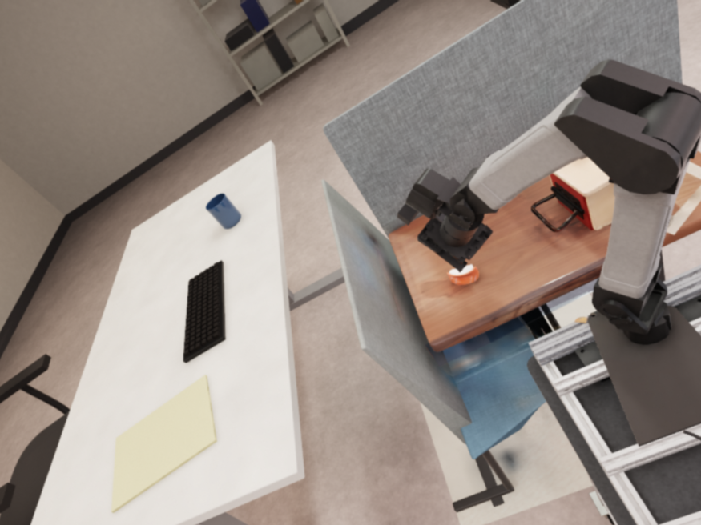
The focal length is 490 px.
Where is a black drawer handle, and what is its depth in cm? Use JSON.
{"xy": [577, 206], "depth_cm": 92.1}
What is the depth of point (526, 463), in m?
1.406
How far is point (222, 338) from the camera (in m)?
1.255
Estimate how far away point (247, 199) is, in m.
1.757
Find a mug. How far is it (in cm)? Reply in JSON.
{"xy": [217, 211], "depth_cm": 161.9}
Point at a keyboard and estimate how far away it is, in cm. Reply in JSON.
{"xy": [211, 303], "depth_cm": 137.6}
